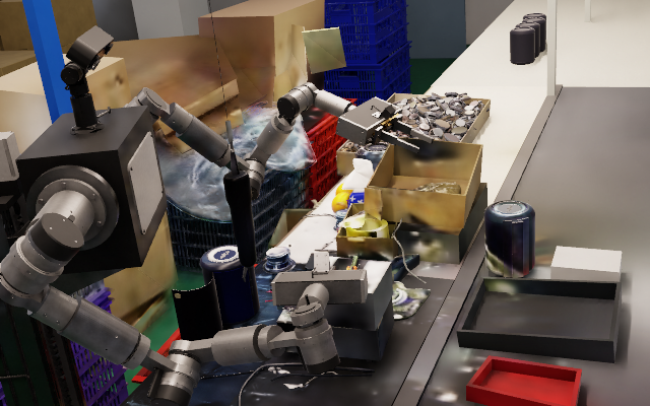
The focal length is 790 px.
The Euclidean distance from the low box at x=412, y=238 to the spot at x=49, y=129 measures 3 feet.
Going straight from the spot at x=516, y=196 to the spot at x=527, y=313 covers 2 feet.
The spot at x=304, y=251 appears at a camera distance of 7 feet.
